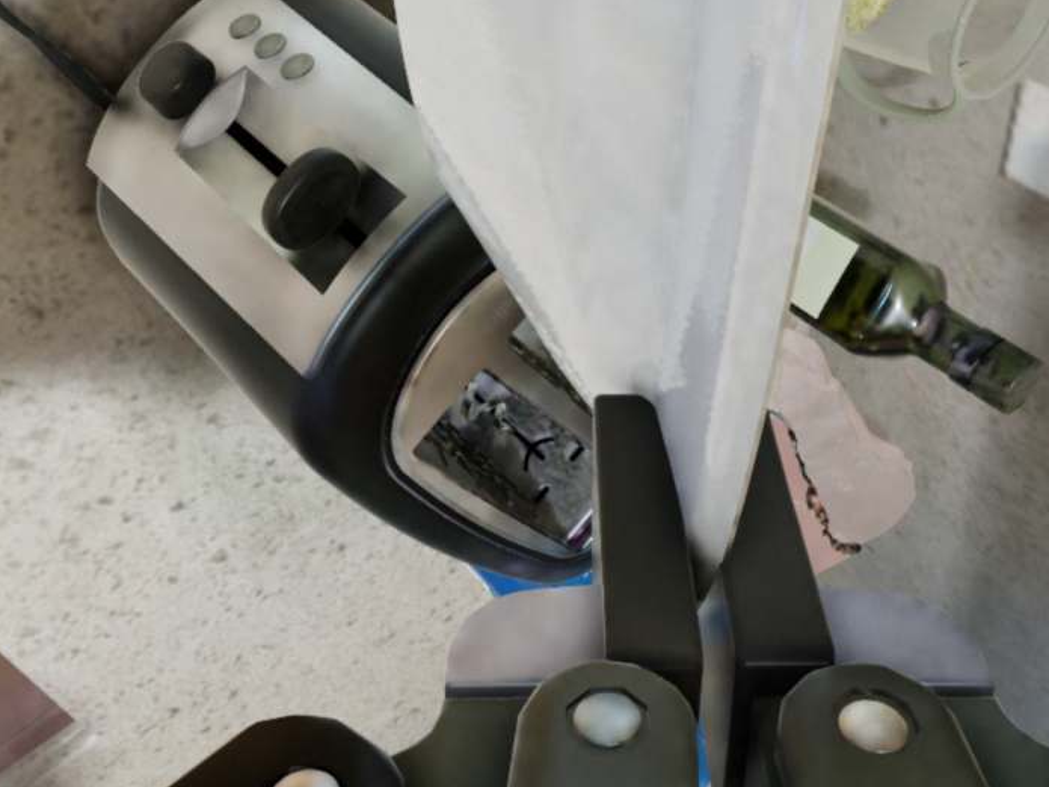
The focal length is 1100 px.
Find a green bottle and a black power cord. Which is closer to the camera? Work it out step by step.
Green bottle: pixel (849, 283), depth ~ 54.3 cm
Black power cord: pixel (61, 61), depth ~ 42.0 cm
Comparison: 42.0 < 54.3
Closer to the camera: black power cord
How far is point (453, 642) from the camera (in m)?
0.083
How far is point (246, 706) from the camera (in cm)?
72.3
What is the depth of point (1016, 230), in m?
0.679
